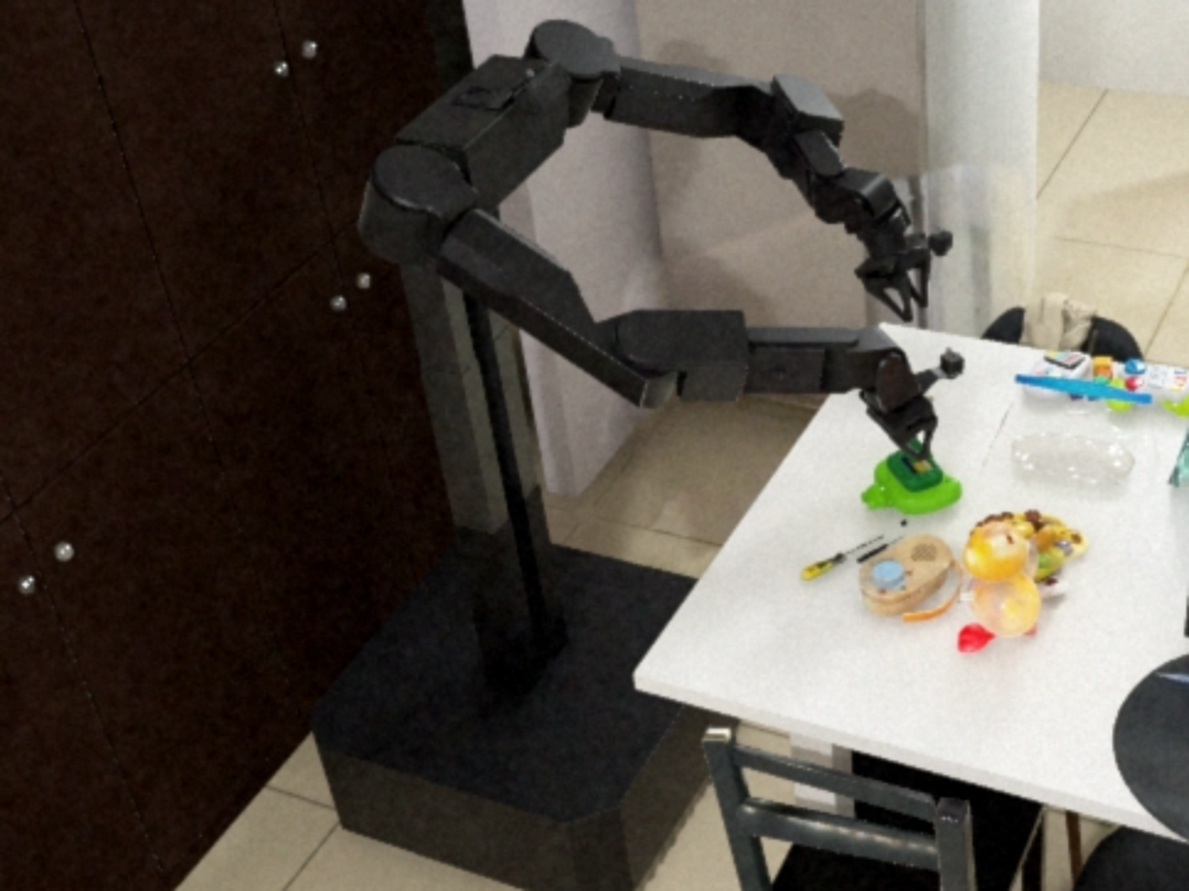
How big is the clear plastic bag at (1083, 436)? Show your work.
Actual span ≈ 21.6 cm
Endpoints: (999, 424), (1156, 447)
Apparent span = √((1156 − 999)² + (447 − 424)²) = 159 px
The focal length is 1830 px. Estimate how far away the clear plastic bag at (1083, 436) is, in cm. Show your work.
Distance from the camera = focal length × actual span ÷ apparent span = 1830 × 21.6 ÷ 159 = 248.6 cm
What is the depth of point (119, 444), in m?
2.797
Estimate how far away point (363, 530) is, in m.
3.442
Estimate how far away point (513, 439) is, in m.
2.886
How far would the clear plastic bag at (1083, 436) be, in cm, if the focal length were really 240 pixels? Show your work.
Distance from the camera = focal length × actual span ÷ apparent span = 240 × 21.6 ÷ 159 = 32.6 cm
